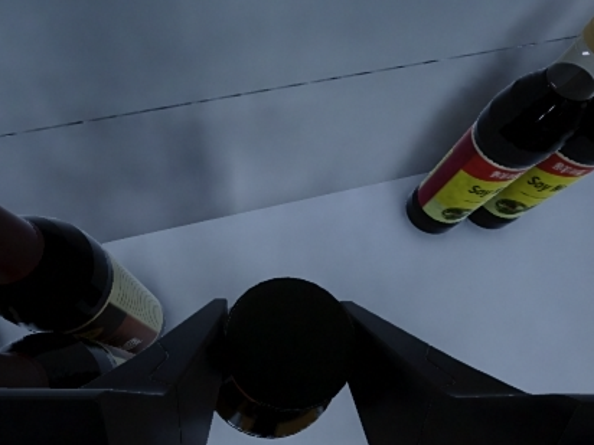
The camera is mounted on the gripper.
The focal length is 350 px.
### need distance the soy bottle at (475, 160) to the dark bottle at (38, 261)
Use a full sentence.
The soy bottle at (475, 160) and the dark bottle at (38, 261) are 32.3 centimeters apart.

### The spot at pixel (78, 163) vs the spot at pixel (16, 382): how much deeper into the scene is the first? Use a full sentence.
Measured from the camera, the spot at pixel (78, 163) sits behind the spot at pixel (16, 382) by 13.3 centimeters.

### Not the pixel distance, the real one: how far is the spot at pixel (16, 382) from the spot at pixel (542, 28)? Use a full sentence.
Between the spot at pixel (16, 382) and the spot at pixel (542, 28), the distance is 39.6 centimeters.

### What's the range from the camera to the soy bottle at (475, 160)? Use a full sentence.
The soy bottle at (475, 160) lies at roughly 31.7 centimeters from the camera.

### Distance of the spot at pixel (0, 331) from the lens? Use a full sentence.
Along the camera's viewing axis, the spot at pixel (0, 331) is 29.8 centimeters out.

### Camera distance of the dark bottle at (38, 261)? Use a full sentence.
The dark bottle at (38, 261) appears at a camera distance of 16.0 centimeters.

### Find the distance between the spot at pixel (130, 349) and the spot at pixel (32, 149). Use a full sentence.
The vector from the spot at pixel (130, 349) to the spot at pixel (32, 149) has a length of 16.9 centimeters.

### From this vantage point, how far off is the spot at pixel (38, 337)? Use a full sentence.
The depth of the spot at pixel (38, 337) is 15.6 centimeters.

